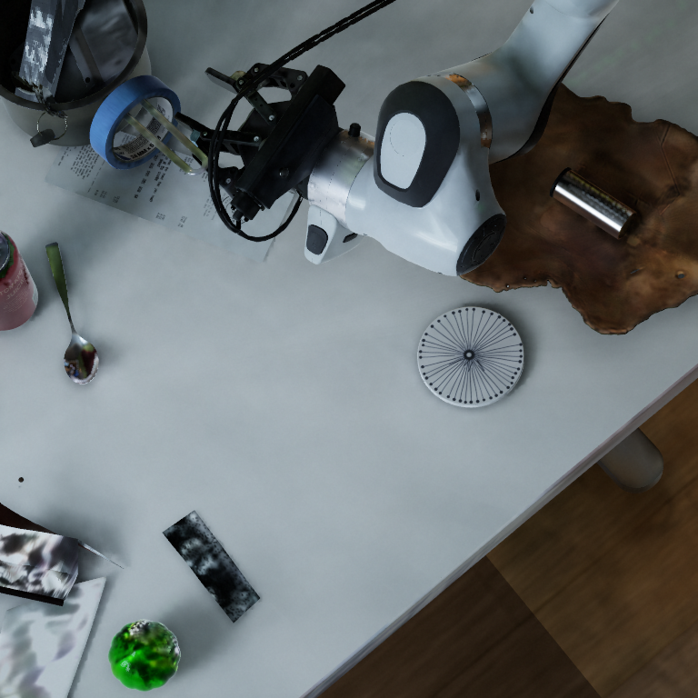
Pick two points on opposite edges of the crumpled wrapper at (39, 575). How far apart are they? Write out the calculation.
Real size ~ 6.4 cm
Edges: (29, 598), (59, 535)
Size in the image = sqrt((59 - 29)**2 + (598 - 535)**2) = 70 px
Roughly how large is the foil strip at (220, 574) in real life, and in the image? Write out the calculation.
Real size ~ 11.0 cm
Edges: (178, 521), (247, 609)
Size in the image = sqrt((247 - 178)**2 + (609 - 521)**2) = 112 px
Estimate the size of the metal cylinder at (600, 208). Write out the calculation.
Real size ~ 8.6 cm
Edges: (555, 179), (629, 228)
Size in the image = sqrt((629 - 555)**2 + (228 - 179)**2) = 89 px
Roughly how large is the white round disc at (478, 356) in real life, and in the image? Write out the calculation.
Real size ~ 10.2 cm
Edges: (417, 356), (524, 356)
Size in the image = 524 - 417 = 107 px
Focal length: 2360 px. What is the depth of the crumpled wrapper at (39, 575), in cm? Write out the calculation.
Distance = focal length * real size / size in the image = 2360 * 6.4 / 70 = 215.8 cm
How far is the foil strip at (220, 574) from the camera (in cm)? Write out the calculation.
Distance = focal length * real size / size in the image = 2360 * 11.0 / 112 = 231.8 cm
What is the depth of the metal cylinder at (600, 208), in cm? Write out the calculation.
Distance = focal length * real size / size in the image = 2360 * 8.6 / 89 = 228.0 cm
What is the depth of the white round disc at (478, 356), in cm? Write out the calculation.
Distance = focal length * real size / size in the image = 2360 * 10.2 / 107 = 225.0 cm
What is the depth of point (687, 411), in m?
3.004
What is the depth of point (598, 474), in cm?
298.5
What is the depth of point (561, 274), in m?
2.253
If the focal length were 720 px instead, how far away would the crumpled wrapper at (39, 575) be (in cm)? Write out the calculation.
Distance = focal length * real size / size in the image = 720 * 6.4 / 70 = 65.8 cm
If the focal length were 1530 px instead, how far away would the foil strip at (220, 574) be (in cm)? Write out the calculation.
Distance = focal length * real size / size in the image = 1530 * 11.0 / 112 = 150.3 cm
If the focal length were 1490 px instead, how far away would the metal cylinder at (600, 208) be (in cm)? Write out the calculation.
Distance = focal length * real size / size in the image = 1490 * 8.6 / 89 = 144.0 cm
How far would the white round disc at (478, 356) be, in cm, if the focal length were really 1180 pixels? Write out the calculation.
Distance = focal length * real size / size in the image = 1180 * 10.2 / 107 = 112.5 cm
